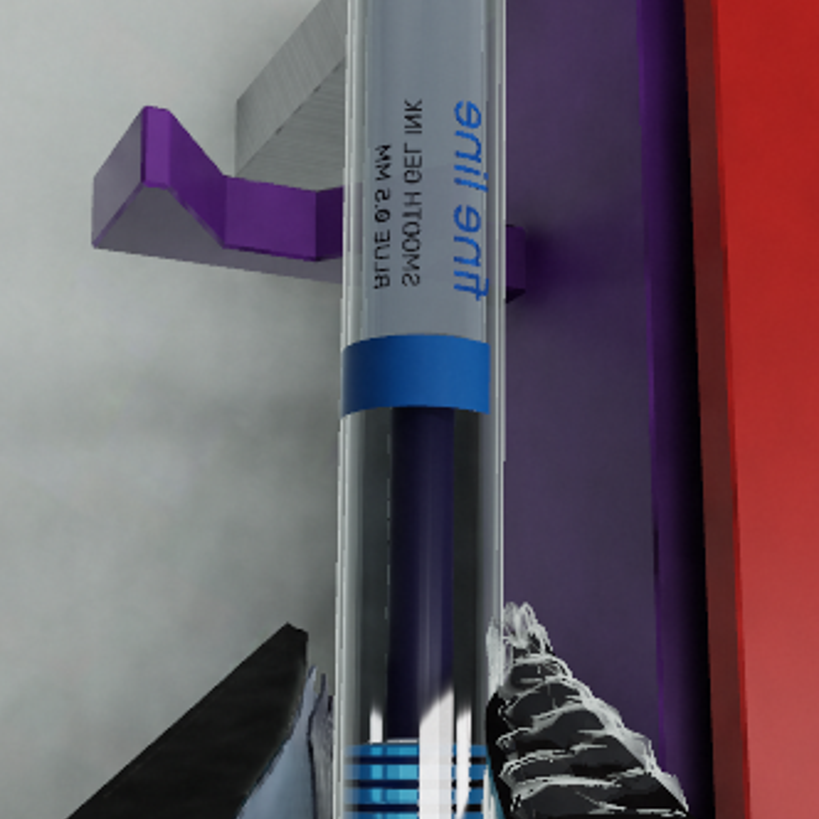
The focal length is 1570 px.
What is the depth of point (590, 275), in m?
0.126
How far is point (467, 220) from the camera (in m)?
0.104
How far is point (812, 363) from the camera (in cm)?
11.4
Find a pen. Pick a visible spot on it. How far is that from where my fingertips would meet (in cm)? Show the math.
Where the fingertips would meet: at (412, 709), depth ~ 11.0 cm
Pen: at (393, 341), depth ~ 10.2 cm
Ahead = object depth - fingertip depth = 10.2 - 11.0 = -0.8 cm
Right of the fingertips ~ -0.1 cm
Down from the fingertips ~ -2.5 cm
Distance = sqrt(ahead**2 + right**2 + down**2) = sqrt((-0.8)**2 + (-0.1)**2 + (-2.5)**2) = 2.6 cm
